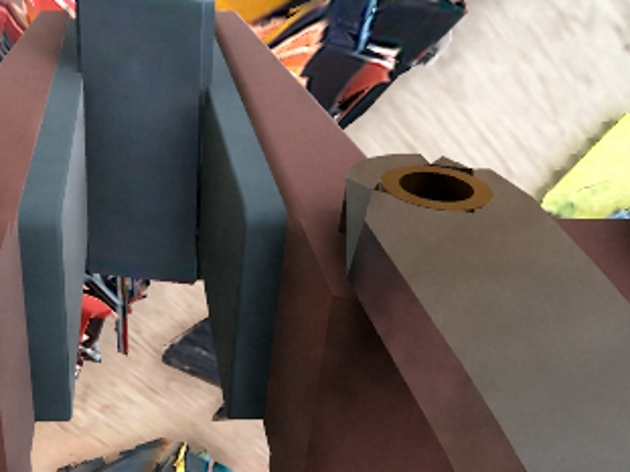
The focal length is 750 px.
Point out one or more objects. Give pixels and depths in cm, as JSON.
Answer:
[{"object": "grey scrap", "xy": [148, 67], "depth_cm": 7.6}]

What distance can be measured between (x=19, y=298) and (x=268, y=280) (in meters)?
0.018

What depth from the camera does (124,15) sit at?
74 millimetres

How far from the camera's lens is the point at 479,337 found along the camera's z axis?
32 millimetres

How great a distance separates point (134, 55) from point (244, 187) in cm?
2.7

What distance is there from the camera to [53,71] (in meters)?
0.076

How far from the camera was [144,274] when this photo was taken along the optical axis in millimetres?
86

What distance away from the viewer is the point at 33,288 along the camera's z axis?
5.2 centimetres

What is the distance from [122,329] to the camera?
20.0 centimetres

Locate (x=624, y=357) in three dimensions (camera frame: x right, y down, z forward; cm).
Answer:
(1.2, 0.5, 3.2)

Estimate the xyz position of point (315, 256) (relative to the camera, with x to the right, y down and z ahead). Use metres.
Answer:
(0.000, 0.001, 0.046)

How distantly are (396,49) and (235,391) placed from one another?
0.497 ft

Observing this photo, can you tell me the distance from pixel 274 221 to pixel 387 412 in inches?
0.60

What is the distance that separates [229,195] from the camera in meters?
0.060

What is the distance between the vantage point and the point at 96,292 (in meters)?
0.193
